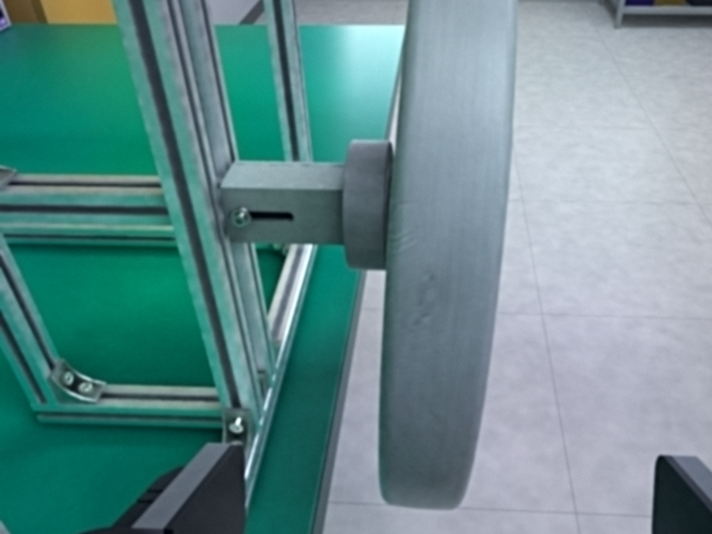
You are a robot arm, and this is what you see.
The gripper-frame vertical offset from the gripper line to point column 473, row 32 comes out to 112 mm up.
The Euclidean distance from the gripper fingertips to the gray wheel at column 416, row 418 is 76 mm.
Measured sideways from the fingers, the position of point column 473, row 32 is 9 mm to the right.
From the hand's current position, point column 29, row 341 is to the left.
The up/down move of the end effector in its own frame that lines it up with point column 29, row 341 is 30 mm down.
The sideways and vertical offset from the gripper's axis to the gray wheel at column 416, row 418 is 9 mm to the left and 13 mm down.
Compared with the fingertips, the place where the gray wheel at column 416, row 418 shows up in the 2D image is higher.
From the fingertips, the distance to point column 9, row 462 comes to 398 mm.
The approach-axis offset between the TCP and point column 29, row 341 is 247 mm.
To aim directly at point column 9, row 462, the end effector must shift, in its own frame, down.
